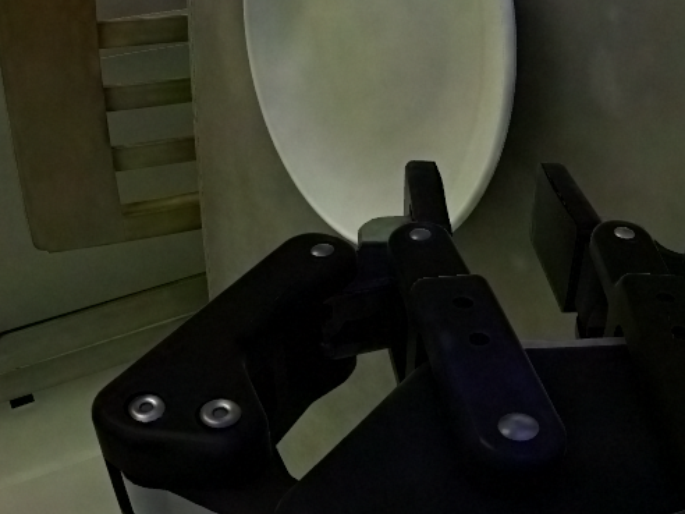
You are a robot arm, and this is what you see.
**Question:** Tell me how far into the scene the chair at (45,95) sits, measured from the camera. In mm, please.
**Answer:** It's roughly 598 millimeters from the lens.

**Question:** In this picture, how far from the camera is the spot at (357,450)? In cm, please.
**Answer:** Estimated at 8.3 centimeters.

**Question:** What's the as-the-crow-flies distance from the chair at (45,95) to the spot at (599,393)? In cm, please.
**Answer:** ~62.1 centimeters

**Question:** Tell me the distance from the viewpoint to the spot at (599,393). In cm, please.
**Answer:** I'd estimate 9.0 centimeters.

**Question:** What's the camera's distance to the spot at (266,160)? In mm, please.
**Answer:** The spot at (266,160) sits about 442 millimeters away.

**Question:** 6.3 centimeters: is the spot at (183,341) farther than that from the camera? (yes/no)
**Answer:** Yes.

